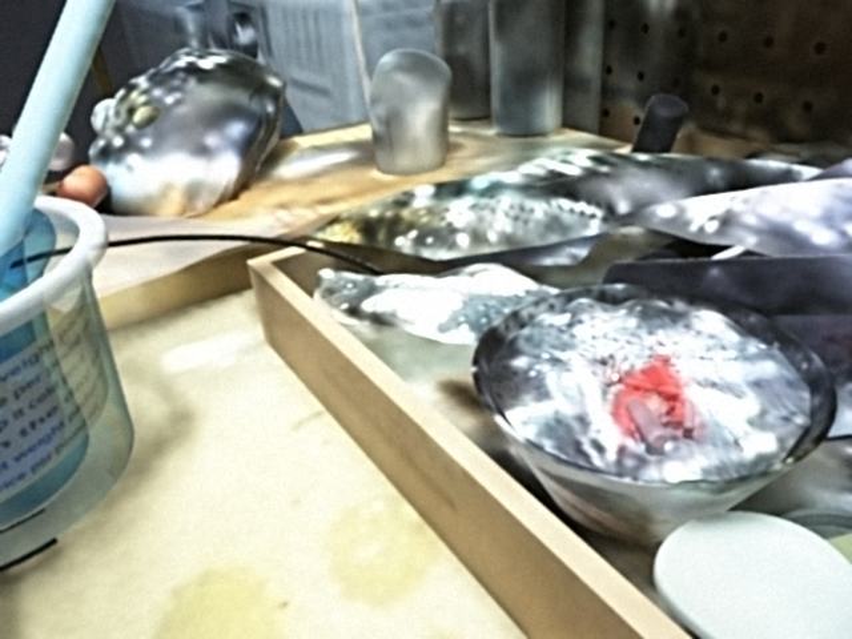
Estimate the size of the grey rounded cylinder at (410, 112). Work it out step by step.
Physical span ≈ 6.3 cm
Endpoints: (410, 49), (410, 175)
Span in pixels = 175 − 49 = 126 px
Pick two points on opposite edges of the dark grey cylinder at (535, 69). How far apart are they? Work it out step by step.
Physical span ≈ 3.9 cm
Endpoints: (491, 69), (563, 69)
Span in pixels = 563 − 491 = 72 px
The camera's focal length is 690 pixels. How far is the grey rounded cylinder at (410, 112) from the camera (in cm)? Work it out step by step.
Distance = focal length × physical span / span in pixels = 690 × 6.3 / 126 = 34.5 cm
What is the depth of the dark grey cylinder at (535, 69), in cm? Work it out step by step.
Distance = focal length × physical span / span in pixels = 690 × 3.9 / 72 = 37.4 cm
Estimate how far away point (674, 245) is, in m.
0.211
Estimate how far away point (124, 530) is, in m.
0.180
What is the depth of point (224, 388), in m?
0.233
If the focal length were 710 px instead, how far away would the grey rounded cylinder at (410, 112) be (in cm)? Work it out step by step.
Distance = focal length × physical span / span in pixels = 710 × 6.3 / 126 = 35.5 cm
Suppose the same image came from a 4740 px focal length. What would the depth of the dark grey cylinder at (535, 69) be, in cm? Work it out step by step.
Distance = focal length × physical span / span in pixels = 4740 × 3.9 / 72 = 256.8 cm
